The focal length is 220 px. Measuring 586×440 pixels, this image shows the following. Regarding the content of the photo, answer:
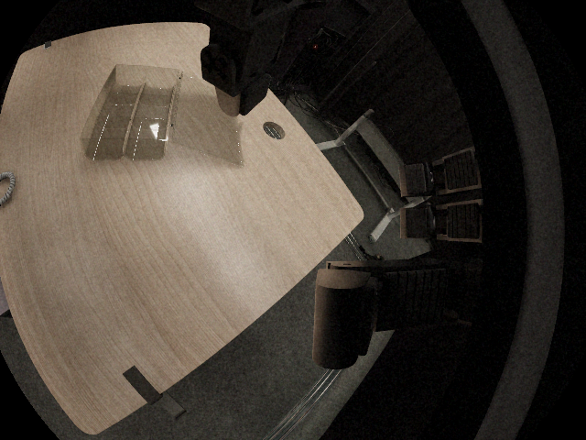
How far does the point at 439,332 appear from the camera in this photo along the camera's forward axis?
37.57 inches

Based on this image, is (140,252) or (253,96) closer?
(253,96)

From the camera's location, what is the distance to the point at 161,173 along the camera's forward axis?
25.7 centimetres

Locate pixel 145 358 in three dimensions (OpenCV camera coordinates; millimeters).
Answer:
(-155, 146, 163)

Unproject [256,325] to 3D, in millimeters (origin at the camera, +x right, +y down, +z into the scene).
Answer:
(-150, 439, 836)

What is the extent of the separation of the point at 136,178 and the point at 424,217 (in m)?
0.316

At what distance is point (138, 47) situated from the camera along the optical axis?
312 millimetres

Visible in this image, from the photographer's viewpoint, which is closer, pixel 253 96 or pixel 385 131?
pixel 253 96

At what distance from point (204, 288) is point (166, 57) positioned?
0.492m

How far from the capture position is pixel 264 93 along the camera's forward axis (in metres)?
0.097

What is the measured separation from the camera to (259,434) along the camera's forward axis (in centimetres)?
60.3

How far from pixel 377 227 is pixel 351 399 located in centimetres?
114.2

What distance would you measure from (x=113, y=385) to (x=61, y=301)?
10.5 cm

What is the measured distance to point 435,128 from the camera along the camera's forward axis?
4.823ft

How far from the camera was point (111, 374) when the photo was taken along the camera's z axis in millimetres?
132

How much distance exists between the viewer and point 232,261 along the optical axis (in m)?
0.266

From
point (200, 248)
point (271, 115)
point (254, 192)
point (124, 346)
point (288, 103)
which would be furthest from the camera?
point (288, 103)
